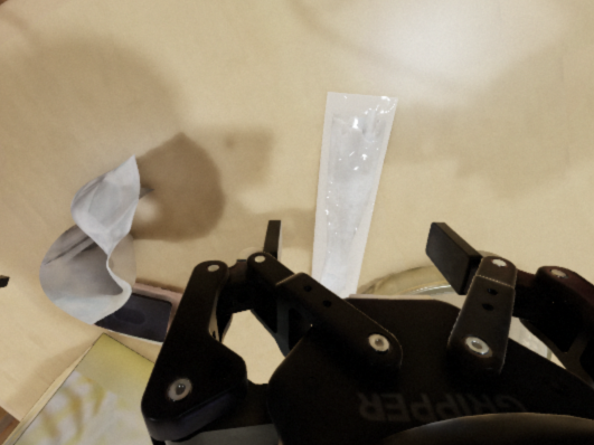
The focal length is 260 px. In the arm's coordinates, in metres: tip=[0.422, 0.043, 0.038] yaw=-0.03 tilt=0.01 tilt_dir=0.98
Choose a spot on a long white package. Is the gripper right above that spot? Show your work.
Long white package: pixel (337, 209)
Spot straight below the gripper: (337, 198)
Error right in the picture ≈ 0.000 m
Error up in the picture ≈ -0.009 m
Picture right, in the arm's axes = (cos(yaw), sin(yaw)) = (cos(-0.03), sin(-0.03)) = (1.000, -0.030)
Picture up, in the arm's axes = (-sin(yaw), cos(yaw)) = (0.030, 1.000)
Move = error right × picture right + error up × picture up = 0.000 × (1.000, -0.030) + (-0.009) × (0.030, 1.000) = (0.000, -0.009) m
Target = tip + move = (0.422, 0.043) + (0.000, -0.009) = (0.422, 0.034) m
Length of the move = √(0.000² + (-0.009)²) = 0.009 m
Lined up (within 0.02 m)? 0.009 < 0.02, so yes
